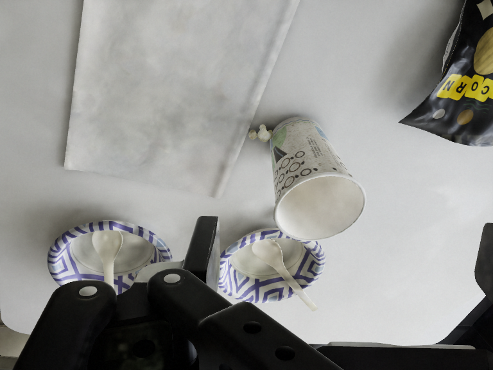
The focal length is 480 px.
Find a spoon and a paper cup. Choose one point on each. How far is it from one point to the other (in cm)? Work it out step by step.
Spoon: pixel (275, 255), depth ≈ 64.9 cm
Paper cup: pixel (330, 202), depth ≈ 50.1 cm
Offset in the image plane ≈ 9.2 cm
Depth offset = 64.9 − 50.1 = 14.8 cm
Total distance = √(offset in the image plane² + depth offset²) = √(9.2² + 14.8²) = 17.4 cm
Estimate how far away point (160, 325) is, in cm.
10.8
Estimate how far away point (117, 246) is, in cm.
60.1
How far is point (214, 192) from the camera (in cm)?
57.0
